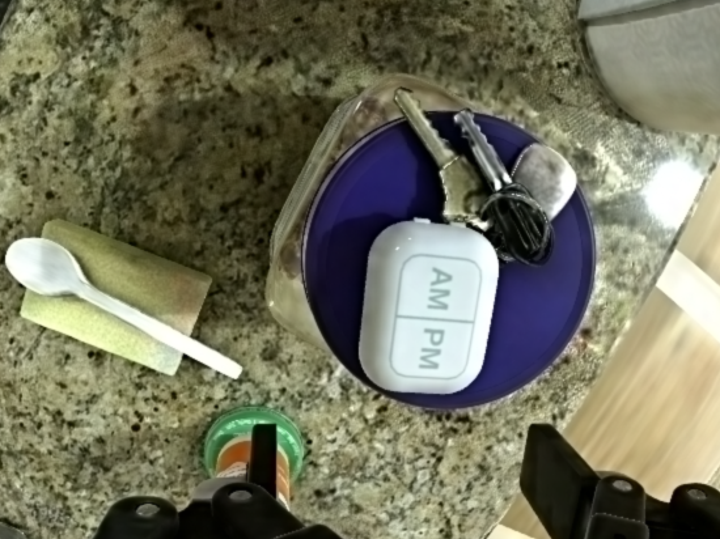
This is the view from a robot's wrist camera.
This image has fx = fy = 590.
The spot at <375, 76> further away than the keys at <546, 182>?
=> Yes.
Find the distance between the keys at <546, 182> and the small white rounded block at <423, 338>.
=> About 7.4 cm.
What's the camera depth reading for the spot at <71, 39>?
=> About 33.2 cm.
The yellow rectangular block at <138, 285> is how far from the camera?
=> About 35.0 cm.
As seen in the photo, which lies farther from the camera: the small white rounded block at <423, 338> or the spot at <701, 318>?
=> The spot at <701, 318>.
how far the spot at <219, 272> from the yellow rectangular block at <138, 285>
=> About 5.4 cm.
Need to know the nearer one: the spot at <502, 463> or the spot at <602, 49>.
=> The spot at <602, 49>.
